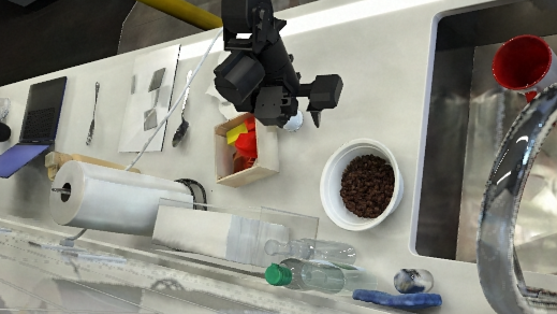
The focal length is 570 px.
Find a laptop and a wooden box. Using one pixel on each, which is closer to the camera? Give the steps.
Laptop: at (47, 119), depth ≈ 210.4 cm
Wooden box: at (263, 167), depth ≈ 113.3 cm
Compare the depths: 113.3 < 210.4
Closer: wooden box
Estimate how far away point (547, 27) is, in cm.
95.5
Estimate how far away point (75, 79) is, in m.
2.02
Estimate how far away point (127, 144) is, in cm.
164.2
